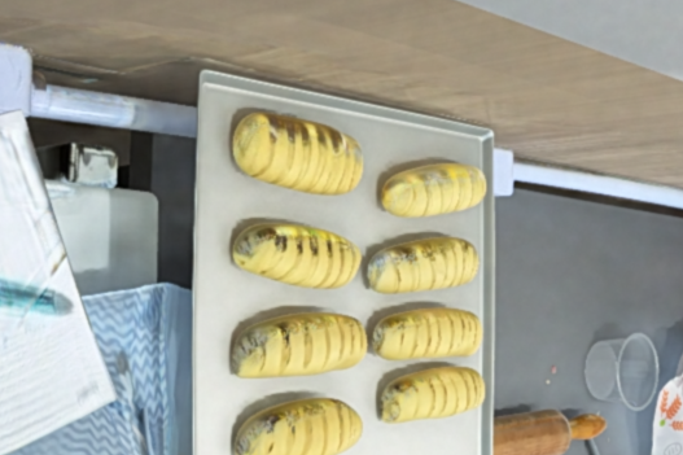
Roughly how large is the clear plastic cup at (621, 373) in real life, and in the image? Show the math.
Real size ≈ 8.9 cm
Opposite edges: (621, 338), (621, 404)
Apparent size = 404 - 338 = 66 px
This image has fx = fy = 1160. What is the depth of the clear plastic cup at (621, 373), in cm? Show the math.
Distance = focal length * real size / apparent size = 1160 * 8.9 / 66 = 156.4 cm
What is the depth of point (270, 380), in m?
0.976
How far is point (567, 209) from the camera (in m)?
1.566
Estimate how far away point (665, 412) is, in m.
1.655
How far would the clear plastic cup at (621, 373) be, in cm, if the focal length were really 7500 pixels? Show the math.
Distance = focal length * real size / apparent size = 7500 * 8.9 / 66 = 1011.4 cm
